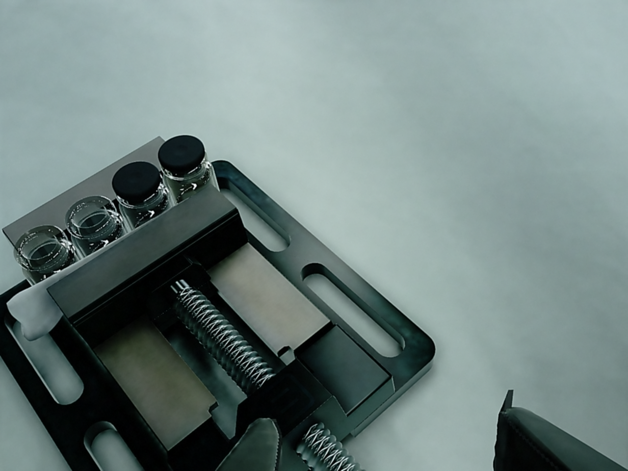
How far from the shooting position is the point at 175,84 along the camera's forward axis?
38.8 cm

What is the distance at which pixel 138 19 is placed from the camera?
432 mm

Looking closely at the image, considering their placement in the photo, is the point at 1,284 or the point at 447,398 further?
the point at 1,284

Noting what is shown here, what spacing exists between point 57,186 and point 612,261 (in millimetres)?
274

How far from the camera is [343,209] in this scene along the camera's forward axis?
320 millimetres

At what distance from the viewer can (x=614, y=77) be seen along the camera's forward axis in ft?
1.19

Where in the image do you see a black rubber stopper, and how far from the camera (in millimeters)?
(184, 153), 266 millimeters

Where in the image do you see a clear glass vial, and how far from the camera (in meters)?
(98,220), 0.272 meters

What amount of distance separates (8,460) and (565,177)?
0.907 ft

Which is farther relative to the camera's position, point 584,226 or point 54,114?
point 54,114

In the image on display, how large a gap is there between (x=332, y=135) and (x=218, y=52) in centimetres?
10.4

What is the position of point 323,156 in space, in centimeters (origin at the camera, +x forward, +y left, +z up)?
(34.3, -0.5, 4.1)

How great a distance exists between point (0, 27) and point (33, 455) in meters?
0.31

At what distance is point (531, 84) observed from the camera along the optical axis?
0.37 metres

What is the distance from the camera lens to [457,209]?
315 millimetres

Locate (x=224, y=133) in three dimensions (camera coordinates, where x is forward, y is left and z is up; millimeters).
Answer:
(359, 49, 56)

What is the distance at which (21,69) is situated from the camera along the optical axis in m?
0.41

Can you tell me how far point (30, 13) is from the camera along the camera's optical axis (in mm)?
446

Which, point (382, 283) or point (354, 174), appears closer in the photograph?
point (382, 283)

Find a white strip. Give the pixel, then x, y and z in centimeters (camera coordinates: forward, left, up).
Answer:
(42, 316), at (25.1, 10.4, -3.1)

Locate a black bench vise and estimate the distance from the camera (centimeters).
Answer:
(176,260), 25.7 centimeters
